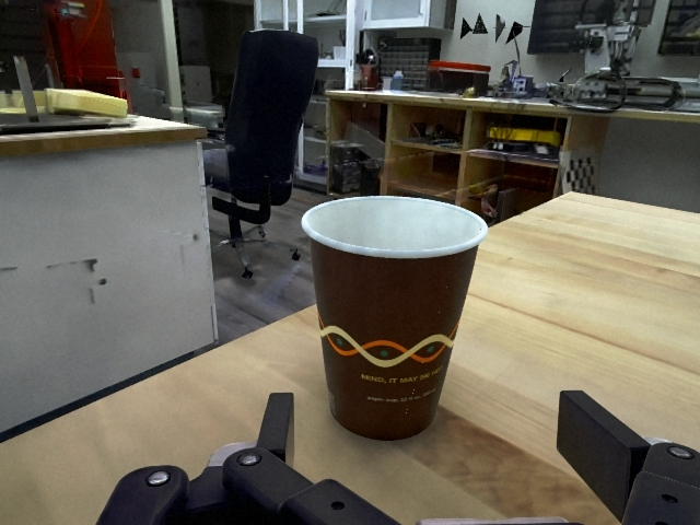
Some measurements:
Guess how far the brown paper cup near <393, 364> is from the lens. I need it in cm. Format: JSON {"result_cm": 21.6}
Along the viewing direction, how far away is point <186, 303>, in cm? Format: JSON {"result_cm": 160.9}
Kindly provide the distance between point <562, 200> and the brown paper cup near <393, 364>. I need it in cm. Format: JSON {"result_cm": 60.4}
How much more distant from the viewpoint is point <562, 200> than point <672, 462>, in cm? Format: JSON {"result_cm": 61.3}
